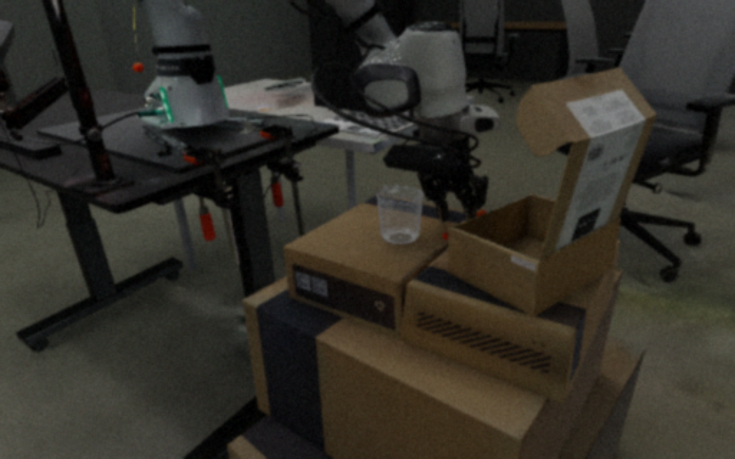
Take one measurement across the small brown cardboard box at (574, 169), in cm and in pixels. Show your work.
Actual span ≈ 33.5 cm
Endpoints: (501, 299), (627, 77)
Apparent span = √((627 − 501)² + (299 − 77)²) = 255 px
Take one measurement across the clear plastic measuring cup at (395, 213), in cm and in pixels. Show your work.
Actual span ≈ 7.1 cm
Endpoints: (379, 212), (420, 215)
Apparent span = √((420 − 379)² + (215 − 212)²) = 41 px
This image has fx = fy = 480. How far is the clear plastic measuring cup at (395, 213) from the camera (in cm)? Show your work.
Distance from the camera = focal length × actual span ÷ apparent span = 480 × 7.1 ÷ 41 = 83.1 cm
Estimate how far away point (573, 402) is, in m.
0.853
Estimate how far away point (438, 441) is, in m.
0.695
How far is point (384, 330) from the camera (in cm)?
79.4
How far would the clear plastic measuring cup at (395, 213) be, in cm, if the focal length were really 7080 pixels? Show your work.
Distance from the camera = focal length × actual span ÷ apparent span = 7080 × 7.1 ÷ 41 = 1226.0 cm
